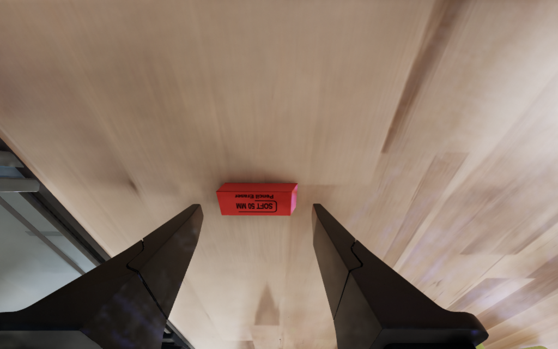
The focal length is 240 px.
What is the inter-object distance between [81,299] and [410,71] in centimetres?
13.3

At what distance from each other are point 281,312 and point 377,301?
0.234m

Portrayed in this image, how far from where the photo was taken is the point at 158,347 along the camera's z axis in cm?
9.5

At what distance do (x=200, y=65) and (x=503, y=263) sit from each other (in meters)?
0.260

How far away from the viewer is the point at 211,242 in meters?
0.172

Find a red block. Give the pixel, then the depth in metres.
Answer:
[235,199], 0.130 metres

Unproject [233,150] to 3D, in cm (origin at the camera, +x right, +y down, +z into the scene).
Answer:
(-2.3, -1.2, 11.7)

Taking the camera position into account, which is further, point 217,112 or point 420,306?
point 217,112

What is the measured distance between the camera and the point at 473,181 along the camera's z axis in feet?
0.428

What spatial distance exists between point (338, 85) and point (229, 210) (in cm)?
8.7

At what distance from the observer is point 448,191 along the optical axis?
0.446ft

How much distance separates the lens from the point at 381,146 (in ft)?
0.379

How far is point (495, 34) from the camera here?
8.3cm

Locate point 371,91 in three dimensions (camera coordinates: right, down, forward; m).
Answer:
(0.038, -0.034, 0.097)

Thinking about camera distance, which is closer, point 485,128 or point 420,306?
point 420,306

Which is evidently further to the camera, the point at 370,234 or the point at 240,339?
the point at 240,339

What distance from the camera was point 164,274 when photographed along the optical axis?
0.094 m

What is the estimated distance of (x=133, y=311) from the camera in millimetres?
78
